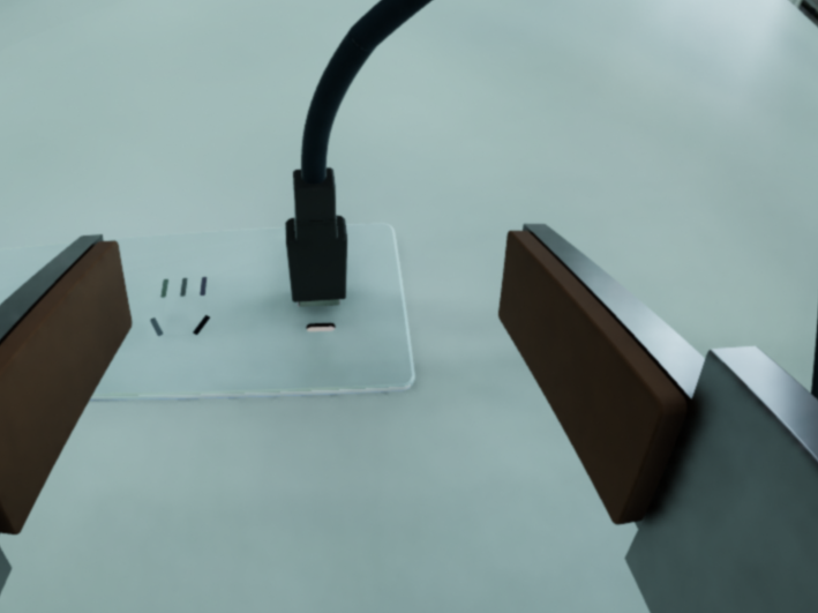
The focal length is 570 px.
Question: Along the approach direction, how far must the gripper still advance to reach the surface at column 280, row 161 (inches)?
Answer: 5.2 inches.

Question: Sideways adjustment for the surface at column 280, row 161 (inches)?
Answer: Left 0.5 inches.

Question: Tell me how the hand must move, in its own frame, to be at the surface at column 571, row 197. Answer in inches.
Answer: Right 3.8 inches, then down 0.6 inches, then forward 4.5 inches.

